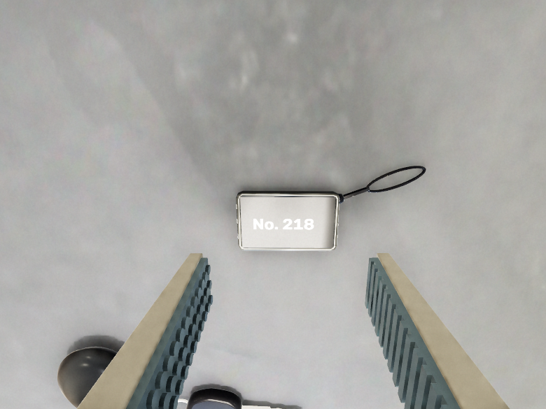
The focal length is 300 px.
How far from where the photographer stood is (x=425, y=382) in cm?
6.3

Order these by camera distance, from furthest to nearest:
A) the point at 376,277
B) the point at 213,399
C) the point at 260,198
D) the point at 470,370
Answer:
the point at 213,399 > the point at 260,198 > the point at 376,277 > the point at 470,370

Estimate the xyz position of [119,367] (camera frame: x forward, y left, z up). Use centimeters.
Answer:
(6.6, 3.1, -3.3)

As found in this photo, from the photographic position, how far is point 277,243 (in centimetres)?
14.2

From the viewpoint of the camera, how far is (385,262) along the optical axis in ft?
0.324

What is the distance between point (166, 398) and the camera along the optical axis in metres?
0.070

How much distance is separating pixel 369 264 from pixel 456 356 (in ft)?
0.133

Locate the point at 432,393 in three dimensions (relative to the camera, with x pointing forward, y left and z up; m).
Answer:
(0.060, -0.031, -0.036)

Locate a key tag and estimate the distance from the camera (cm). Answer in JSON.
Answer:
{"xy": [299, 232], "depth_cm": 14.0}

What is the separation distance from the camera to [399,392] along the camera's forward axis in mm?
78

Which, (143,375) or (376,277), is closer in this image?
(143,375)

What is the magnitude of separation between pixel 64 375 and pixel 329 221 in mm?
154

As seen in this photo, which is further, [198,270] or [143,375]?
[198,270]

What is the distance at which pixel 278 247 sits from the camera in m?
0.143

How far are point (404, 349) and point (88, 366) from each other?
158mm

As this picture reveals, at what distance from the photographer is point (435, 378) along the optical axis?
0.062 m

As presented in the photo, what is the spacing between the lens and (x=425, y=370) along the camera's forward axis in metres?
0.063

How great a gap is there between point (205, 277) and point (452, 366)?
0.070 meters
